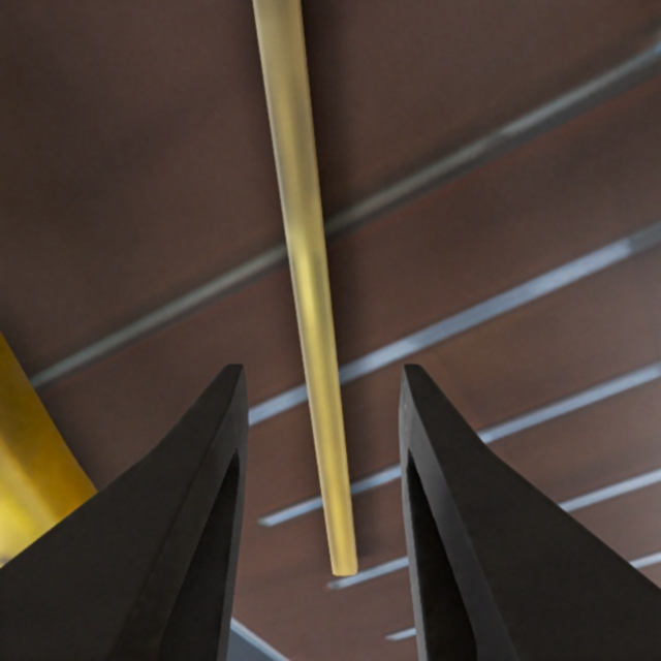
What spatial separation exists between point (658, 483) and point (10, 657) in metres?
0.162

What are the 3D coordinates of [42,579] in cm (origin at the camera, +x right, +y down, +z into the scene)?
(-2.7, 2.4, 7.0)

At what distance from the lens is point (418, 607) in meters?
0.114

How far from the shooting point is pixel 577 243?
13.8cm

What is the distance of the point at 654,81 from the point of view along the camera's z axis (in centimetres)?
11.8

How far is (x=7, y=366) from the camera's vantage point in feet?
0.474

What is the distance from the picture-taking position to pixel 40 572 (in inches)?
2.81

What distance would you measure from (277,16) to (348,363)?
0.240 feet

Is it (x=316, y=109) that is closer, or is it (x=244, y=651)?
(x=316, y=109)

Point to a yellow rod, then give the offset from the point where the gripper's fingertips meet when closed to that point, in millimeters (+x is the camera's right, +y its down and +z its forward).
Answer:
(271,34), offset (-8, -54, -24)

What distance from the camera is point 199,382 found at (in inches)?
6.33

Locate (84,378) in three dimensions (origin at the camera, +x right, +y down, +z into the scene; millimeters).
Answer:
(-54, 10, 160)

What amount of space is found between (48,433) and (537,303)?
0.105 m

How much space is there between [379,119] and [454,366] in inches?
2.29

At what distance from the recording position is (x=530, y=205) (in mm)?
133

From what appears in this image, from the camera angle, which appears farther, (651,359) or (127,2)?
(651,359)

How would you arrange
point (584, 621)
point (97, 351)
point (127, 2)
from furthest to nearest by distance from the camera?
point (97, 351) → point (127, 2) → point (584, 621)

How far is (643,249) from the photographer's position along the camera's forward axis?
0.139m
